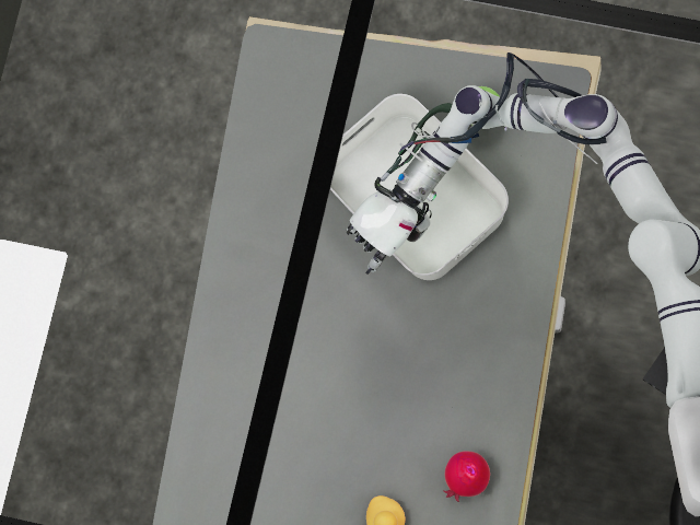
The range from the camera to the pink round fruit located at (470, 470) is 4.31m.
The range from the camera to point (696, 293) is 3.96m.
The range from the camera to point (245, 485) is 2.42m.
The range from the camera to point (381, 150) is 4.52m.
The range from the camera to point (371, 11) is 2.52m.
The range from the camera to point (325, 55) is 4.58m.
Seen from the camera, point (438, 502) lies at a depth of 4.38m.
